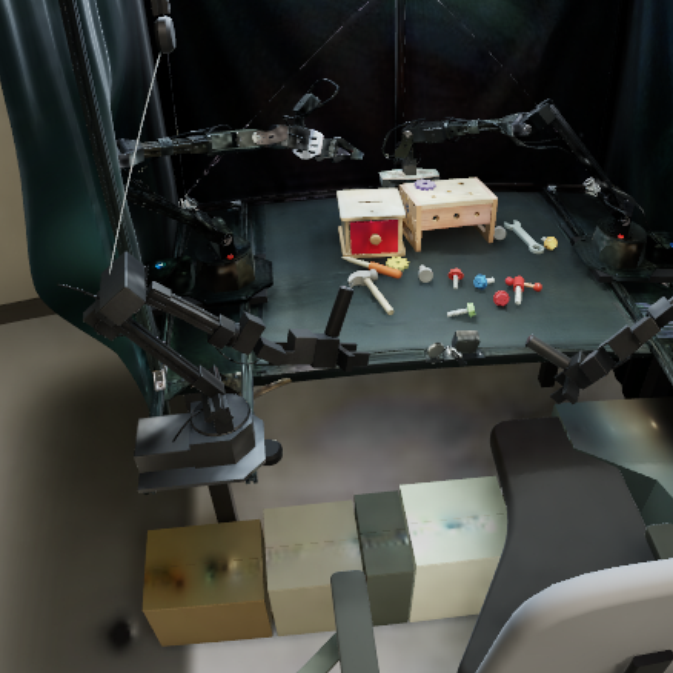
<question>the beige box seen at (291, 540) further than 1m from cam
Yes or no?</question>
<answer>Yes</answer>
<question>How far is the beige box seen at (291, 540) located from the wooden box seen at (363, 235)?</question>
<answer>Straight-line distance, the beige box seen at (291, 540) to the wooden box seen at (363, 235): 0.76m.</answer>
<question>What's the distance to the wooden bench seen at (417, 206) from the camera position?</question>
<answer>The wooden bench seen at (417, 206) is at a depth of 1.58m.</answer>
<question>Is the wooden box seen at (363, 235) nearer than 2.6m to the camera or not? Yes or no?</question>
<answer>Yes</answer>
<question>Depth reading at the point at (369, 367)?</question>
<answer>Along the camera's viewing axis, the point at (369, 367) is 1.33m out.</answer>
